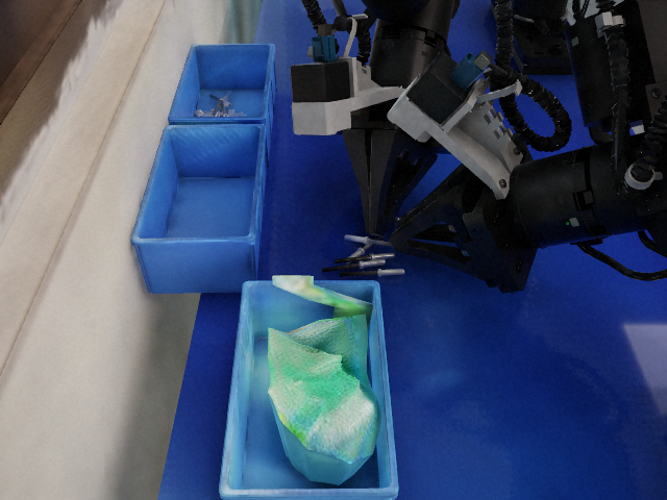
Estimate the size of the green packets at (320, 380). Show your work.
True span ≈ 9.2 cm
Edge pixels: (311, 323), (338, 485)
Span in pixels = √((338 - 311)² + (485 - 323)²) = 164 px
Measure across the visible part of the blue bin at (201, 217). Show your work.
True span ≈ 9.5 cm
Edge pixels: (139, 208), (263, 208)
Span in pixels = 263 - 139 = 124 px
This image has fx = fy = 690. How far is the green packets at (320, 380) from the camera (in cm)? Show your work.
Distance from the camera = focal length × true span / span in pixels = 690 × 9.2 / 164 = 38.7 cm
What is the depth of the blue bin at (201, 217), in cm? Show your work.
Distance from the camera = focal length × true span / span in pixels = 690 × 9.5 / 124 = 52.9 cm
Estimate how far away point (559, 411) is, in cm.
42.0
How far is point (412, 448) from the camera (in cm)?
40.0
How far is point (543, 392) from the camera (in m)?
0.431
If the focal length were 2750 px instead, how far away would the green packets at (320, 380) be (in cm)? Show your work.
Distance from the camera = focal length × true span / span in pixels = 2750 × 9.2 / 164 = 154.3 cm
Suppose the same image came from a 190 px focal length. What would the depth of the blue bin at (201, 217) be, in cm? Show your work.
Distance from the camera = focal length × true span / span in pixels = 190 × 9.5 / 124 = 14.6 cm
